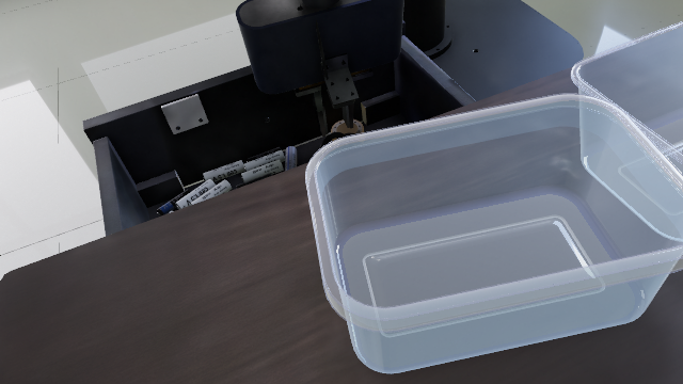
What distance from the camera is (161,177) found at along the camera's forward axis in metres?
0.59

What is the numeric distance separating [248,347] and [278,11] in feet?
1.01

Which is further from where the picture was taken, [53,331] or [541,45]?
[541,45]

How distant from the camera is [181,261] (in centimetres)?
33.5

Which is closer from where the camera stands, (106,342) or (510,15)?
(106,342)

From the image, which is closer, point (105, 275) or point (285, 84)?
point (105, 275)

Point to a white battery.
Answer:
(273,170)

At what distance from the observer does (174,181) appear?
595 mm

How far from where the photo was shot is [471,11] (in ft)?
3.72

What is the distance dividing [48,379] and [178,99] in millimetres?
327

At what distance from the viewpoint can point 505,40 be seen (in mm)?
1042

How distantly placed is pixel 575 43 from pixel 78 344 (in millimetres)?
1013

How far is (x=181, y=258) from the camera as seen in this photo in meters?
0.34

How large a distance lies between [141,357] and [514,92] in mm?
334

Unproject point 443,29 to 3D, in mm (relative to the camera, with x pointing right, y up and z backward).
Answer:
(206, 329, -1032)

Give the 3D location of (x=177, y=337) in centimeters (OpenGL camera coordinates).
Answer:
(-9.6, -8.5, -29.7)

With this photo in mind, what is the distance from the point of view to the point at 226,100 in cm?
56.8

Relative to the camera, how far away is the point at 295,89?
1.717 feet
